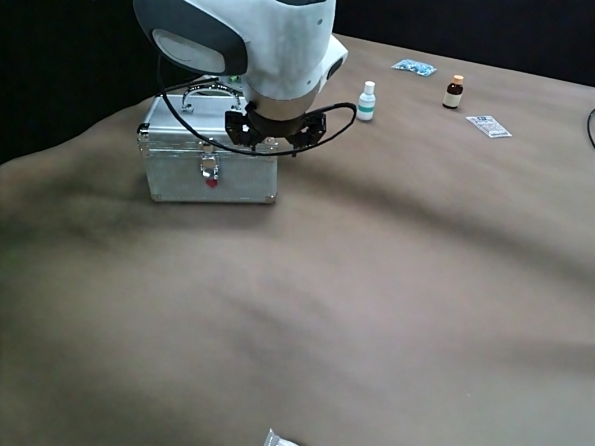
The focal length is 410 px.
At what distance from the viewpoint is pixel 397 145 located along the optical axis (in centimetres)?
104.0

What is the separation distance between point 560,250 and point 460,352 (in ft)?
1.12

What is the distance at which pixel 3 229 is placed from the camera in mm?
737

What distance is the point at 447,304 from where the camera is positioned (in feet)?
2.16

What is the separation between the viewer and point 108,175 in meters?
0.88

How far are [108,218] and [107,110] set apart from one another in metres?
0.43

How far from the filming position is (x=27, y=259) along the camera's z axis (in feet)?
2.25

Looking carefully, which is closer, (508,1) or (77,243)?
(77,243)

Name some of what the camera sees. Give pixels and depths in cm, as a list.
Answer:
- white bottle (364, 106): 110.9 cm
- small brown bottle (452, 89): 118.3 cm
- clear packet (488, 127): 112.3 cm

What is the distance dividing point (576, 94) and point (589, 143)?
365mm

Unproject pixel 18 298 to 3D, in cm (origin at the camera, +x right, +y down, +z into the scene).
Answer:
(-42.4, 11.4, 62.5)

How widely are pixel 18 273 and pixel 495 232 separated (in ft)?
2.78

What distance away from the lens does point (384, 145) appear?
103.6 cm

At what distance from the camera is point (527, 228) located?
81.4 centimetres

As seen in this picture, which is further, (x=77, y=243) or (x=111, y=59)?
(x=111, y=59)

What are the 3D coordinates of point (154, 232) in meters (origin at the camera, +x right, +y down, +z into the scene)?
(-0.261, 0.016, 0.752)

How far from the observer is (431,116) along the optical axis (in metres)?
1.18

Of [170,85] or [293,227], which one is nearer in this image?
[293,227]
